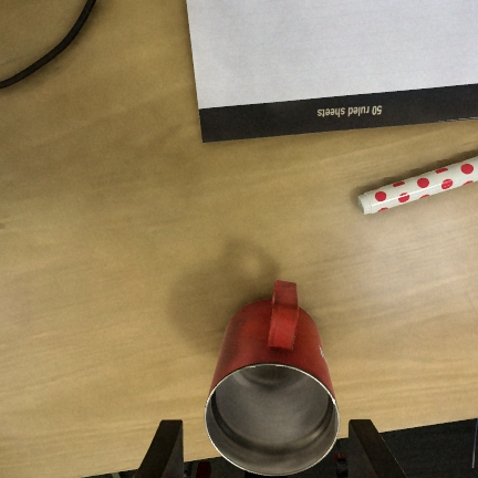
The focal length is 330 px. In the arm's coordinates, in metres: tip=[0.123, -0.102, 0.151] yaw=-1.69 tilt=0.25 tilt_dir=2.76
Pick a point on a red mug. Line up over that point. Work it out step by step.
Red mug: at (263, 345)
Spot straight below the gripper: (270, 271)
Gap right in the picture ≈ -0.002 m
Gap up in the picture ≈ -0.022 m
Picture right, in the arm's axes = (cos(yaw), sin(yaw)) = (cos(-1.69), sin(-1.69)) = (-0.119, -0.993)
Picture up, in the arm's axes = (-sin(yaw), cos(yaw)) = (0.993, -0.119)
Move = gap right × picture right + gap up × picture up = -0.002 × (-0.119, -0.993) + (-0.022) × (0.993, -0.119) = (-0.022, 0.005) m
Goal = tip + move = (0.123, -0.102) + (-0.022, 0.005) = (0.101, -0.097) m
Distance to move = √((-0.022)² + 0.005²) = 0.023 m
Lined up before the move (within 0.02 m)? 0.023 ≥ 0.02, so no
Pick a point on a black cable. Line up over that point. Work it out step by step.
Black cable: at (2, 84)
Spot straight below the gripper: (270, 271)
Gap right in the picture ≈ -0.204 m
Gap up in the picture ≈ 0.147 m
Picture right, in the arm's axes = (cos(yaw), sin(yaw)) = (cos(-1.69), sin(-1.69)) = (-0.119, -0.993)
Picture up, in the arm's axes = (-sin(yaw), cos(yaw)) = (0.993, -0.119)
Move = gap right × picture right + gap up × picture up = -0.204 × (-0.119, -0.993) + 0.147 × (0.993, -0.119) = (0.170, 0.185) m
Goal = tip + move = (0.123, -0.102) + (0.170, 0.185) = (0.293, 0.083) m
Distance to move = √(0.170² + 0.185²) = 0.251 m
Lined up before the move (within 0.02 m)? 0.251 ≥ 0.02, so no
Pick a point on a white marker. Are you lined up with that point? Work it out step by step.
White marker: at (403, 195)
Spot straight below the gripper: (270, 271)
Gap right in the picture ≈ 0.097 m
Gap up in the picture ≈ 0.067 m
Picture right, in the arm's axes = (cos(yaw), sin(yaw)) = (cos(-1.69), sin(-1.69)) = (-0.119, -0.993)
Picture up, in the arm's axes = (-sin(yaw), cos(yaw)) = (0.993, -0.119)
Move = gap right × picture right + gap up × picture up = 0.097 × (-0.119, -0.993) + 0.067 × (0.993, -0.119) = (0.055, -0.104) m
Goal = tip + move = (0.123, -0.102) + (0.055, -0.104) = (0.178, -0.206) m
Distance to move = √(0.055² + (-0.104)²) = 0.118 m
Lined up (within 0.02 m)? 0.118 ≥ 0.02, so no
